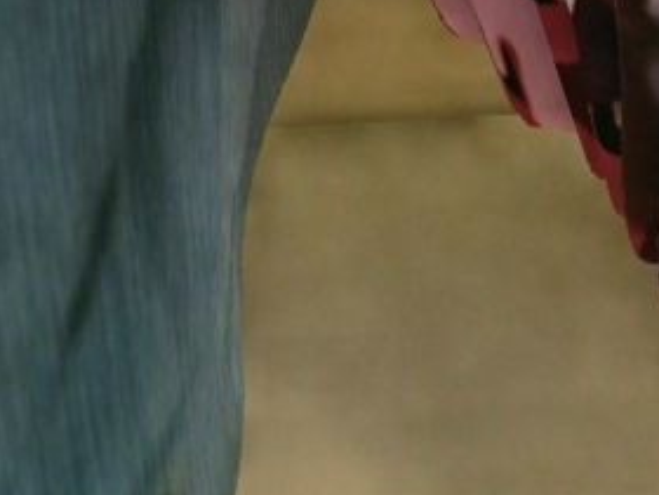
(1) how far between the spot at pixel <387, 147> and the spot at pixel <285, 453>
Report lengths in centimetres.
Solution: Roughly 8.3 centimeters
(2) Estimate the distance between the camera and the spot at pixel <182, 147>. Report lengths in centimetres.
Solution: Roughly 19.0 centimeters
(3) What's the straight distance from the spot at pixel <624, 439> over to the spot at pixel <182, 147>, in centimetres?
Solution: Roughly 18.0 centimeters
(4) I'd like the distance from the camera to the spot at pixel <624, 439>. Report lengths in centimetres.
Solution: Roughly 34.8 centimeters
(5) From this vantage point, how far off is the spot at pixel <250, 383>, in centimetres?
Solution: Roughly 35.4 centimeters
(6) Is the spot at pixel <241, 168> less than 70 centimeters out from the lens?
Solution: Yes
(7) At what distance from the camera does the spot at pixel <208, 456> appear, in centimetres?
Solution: Roughly 22.8 centimeters
